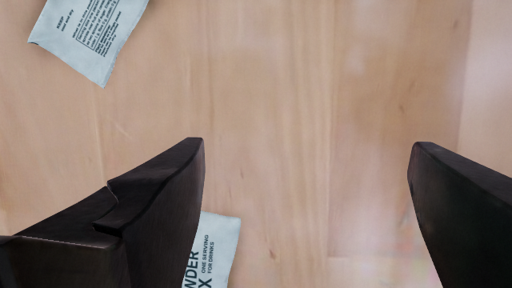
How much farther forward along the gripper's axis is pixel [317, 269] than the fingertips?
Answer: I'd say 1.8 in.
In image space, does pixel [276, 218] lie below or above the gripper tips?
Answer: Pixel [276, 218] appears below the gripper tips in the image.
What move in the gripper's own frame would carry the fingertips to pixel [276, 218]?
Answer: The move is 0.3 in to the left, 2.3 in down and 2.0 in forward.
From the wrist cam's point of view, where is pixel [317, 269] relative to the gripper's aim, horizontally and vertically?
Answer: 0.4 in to the right and 3.1 in down, roughly.
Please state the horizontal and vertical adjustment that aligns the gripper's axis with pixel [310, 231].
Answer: To line the gripper up with pixel [310, 231] in its own frame, it should move 0.3 in to the right and 2.5 in down.
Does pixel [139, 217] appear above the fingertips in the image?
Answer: No.
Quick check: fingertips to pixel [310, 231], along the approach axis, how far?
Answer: 1.9 in ahead.
